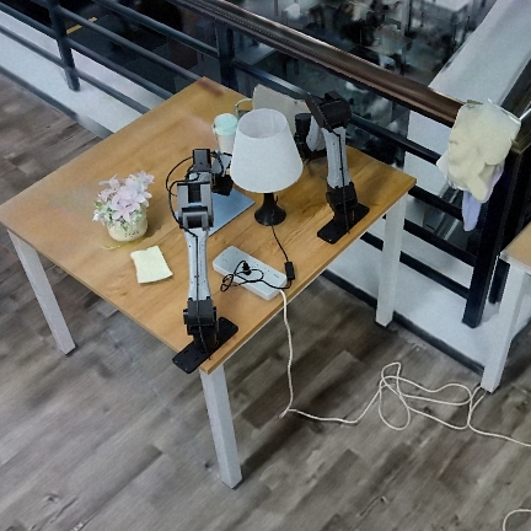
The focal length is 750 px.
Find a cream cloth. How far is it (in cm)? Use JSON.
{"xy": [483, 148], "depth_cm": 231.5}
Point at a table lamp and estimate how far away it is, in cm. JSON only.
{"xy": [262, 156], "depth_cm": 215.6}
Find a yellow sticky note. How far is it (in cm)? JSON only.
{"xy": [150, 259], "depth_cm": 230.1}
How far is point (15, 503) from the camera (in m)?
2.595
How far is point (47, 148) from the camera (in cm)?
395.7
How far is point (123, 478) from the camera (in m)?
2.649
